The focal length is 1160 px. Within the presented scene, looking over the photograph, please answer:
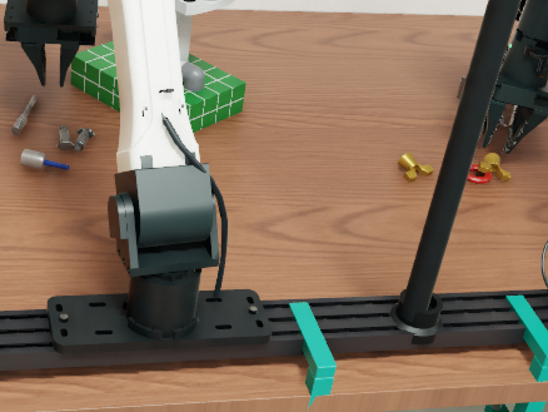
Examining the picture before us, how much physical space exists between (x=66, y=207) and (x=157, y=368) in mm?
277

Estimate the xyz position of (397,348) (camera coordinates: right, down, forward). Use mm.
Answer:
(118, 137, 1108)

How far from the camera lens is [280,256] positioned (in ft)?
4.057

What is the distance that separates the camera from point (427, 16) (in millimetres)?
1848

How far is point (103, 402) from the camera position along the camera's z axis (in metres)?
1.005

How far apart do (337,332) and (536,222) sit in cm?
38.3

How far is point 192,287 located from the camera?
1.006 metres

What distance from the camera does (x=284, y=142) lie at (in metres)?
1.447

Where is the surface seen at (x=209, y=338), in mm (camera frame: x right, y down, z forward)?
(-58, 119, 1032)

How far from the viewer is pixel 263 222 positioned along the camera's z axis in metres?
1.287

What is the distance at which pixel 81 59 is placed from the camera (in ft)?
4.802

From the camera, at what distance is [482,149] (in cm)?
150.3

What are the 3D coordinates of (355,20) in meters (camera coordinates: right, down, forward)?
(0.124, -0.281, 1.796)

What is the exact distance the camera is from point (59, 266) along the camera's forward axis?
1.164 m
